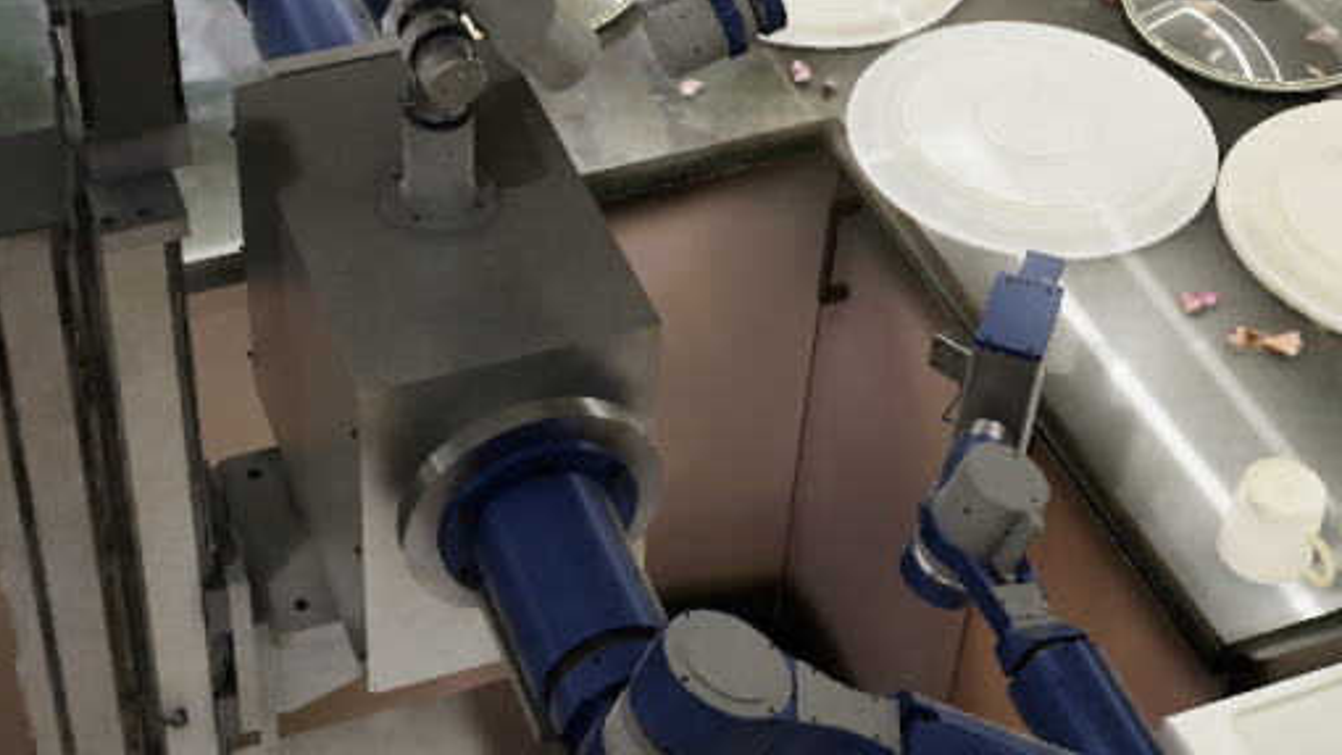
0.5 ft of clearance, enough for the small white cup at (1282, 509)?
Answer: yep
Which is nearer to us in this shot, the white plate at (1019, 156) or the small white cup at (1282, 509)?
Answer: the small white cup
